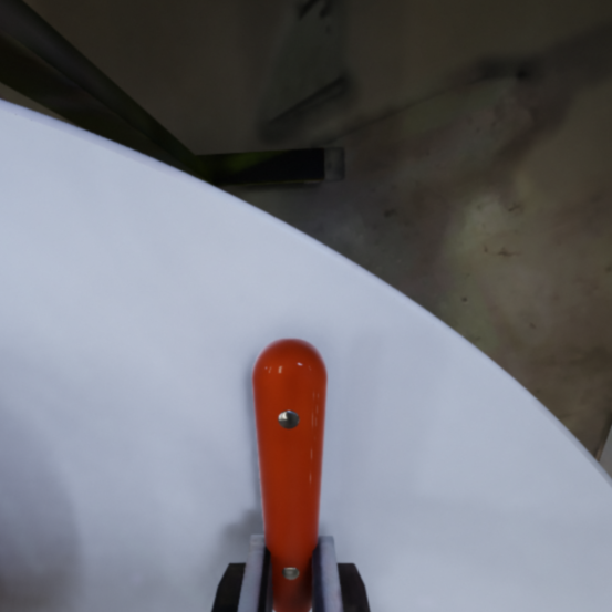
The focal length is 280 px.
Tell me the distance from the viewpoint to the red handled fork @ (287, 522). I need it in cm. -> 6.7 cm
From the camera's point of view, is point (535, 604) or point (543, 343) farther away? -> Point (543, 343)
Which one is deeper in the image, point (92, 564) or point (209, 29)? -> Point (209, 29)
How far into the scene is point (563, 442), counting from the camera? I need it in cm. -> 9.5 cm
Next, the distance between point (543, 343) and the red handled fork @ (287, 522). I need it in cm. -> 110.8 cm
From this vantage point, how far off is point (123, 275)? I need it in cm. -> 8.0 cm
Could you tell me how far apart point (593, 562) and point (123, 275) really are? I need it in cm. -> 20.4 cm
